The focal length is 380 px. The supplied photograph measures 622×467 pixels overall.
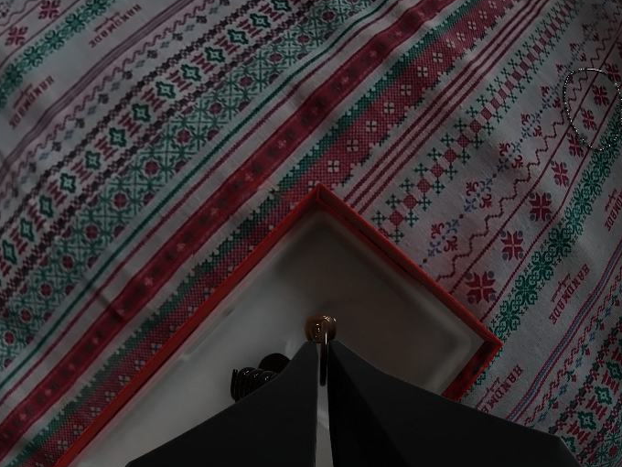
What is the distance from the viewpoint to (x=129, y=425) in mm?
144

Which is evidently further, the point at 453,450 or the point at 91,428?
the point at 91,428

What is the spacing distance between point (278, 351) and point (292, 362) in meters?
0.076

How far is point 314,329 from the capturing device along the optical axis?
0.112 meters

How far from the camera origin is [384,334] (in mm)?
152

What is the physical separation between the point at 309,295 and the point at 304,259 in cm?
1.5

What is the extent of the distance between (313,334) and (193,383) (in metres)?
0.071

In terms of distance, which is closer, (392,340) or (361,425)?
(361,425)

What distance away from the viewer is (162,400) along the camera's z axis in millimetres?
147

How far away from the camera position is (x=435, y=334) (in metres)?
0.152

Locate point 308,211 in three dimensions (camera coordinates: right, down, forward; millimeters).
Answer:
(-1, -9, 148)

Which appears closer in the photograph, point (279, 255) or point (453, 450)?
point (453, 450)

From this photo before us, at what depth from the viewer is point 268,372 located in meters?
0.136

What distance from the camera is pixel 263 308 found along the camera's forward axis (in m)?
0.154

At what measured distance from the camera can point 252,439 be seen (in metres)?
0.040

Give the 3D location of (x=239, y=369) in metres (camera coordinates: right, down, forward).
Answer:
(-0.030, 0.057, 0.150)

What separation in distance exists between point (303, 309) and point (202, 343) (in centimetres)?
4.5
